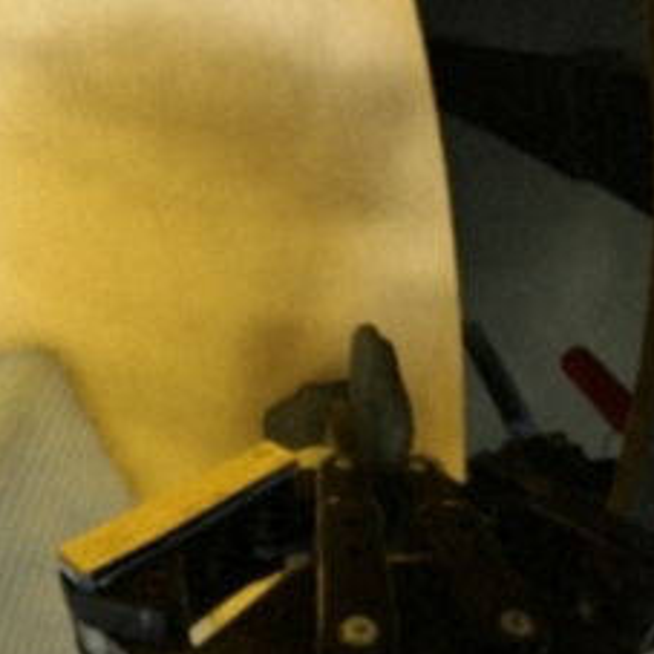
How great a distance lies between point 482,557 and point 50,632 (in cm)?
15.2

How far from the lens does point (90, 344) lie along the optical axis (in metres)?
0.211

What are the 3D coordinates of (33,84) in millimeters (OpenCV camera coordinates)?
(-99, -89, 155)

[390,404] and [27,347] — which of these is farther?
[27,347]

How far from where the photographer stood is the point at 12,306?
19.8 centimetres

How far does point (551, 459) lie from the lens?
0.241 metres

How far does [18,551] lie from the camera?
14.6cm

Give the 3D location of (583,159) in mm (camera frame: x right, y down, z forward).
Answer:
(159, -104, 294)

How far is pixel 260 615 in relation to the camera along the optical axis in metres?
0.077

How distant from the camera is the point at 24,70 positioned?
152 millimetres

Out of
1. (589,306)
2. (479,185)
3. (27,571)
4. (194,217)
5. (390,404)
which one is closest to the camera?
(390,404)

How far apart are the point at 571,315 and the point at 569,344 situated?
0.251ft

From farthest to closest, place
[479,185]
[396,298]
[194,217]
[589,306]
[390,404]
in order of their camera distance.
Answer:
[589,306] → [479,185] → [396,298] → [194,217] → [390,404]

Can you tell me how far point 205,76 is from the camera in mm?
163

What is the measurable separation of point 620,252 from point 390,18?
1084 millimetres

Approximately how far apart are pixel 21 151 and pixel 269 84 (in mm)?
93

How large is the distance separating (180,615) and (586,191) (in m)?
1.102

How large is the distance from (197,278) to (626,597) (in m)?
0.175

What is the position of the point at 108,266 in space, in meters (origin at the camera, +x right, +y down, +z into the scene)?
(-0.084, -0.025, 0.194)

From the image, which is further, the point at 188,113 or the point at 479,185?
the point at 479,185

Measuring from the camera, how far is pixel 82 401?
0.226 metres

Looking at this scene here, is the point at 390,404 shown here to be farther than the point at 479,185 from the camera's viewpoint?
No

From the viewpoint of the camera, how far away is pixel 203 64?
161mm
